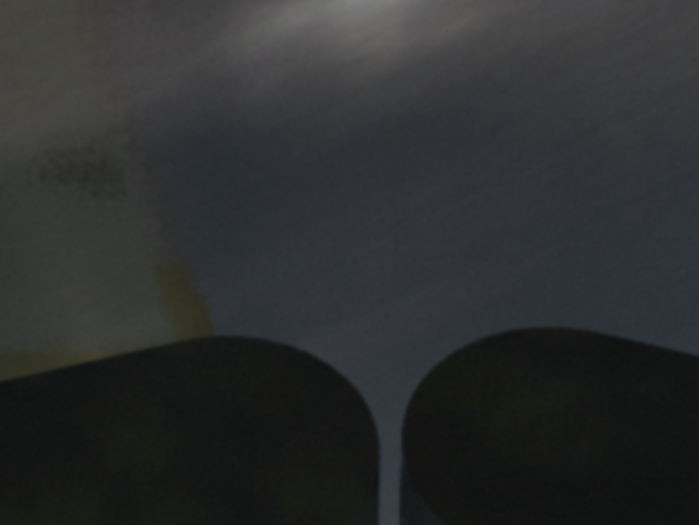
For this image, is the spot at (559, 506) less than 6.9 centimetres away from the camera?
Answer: No
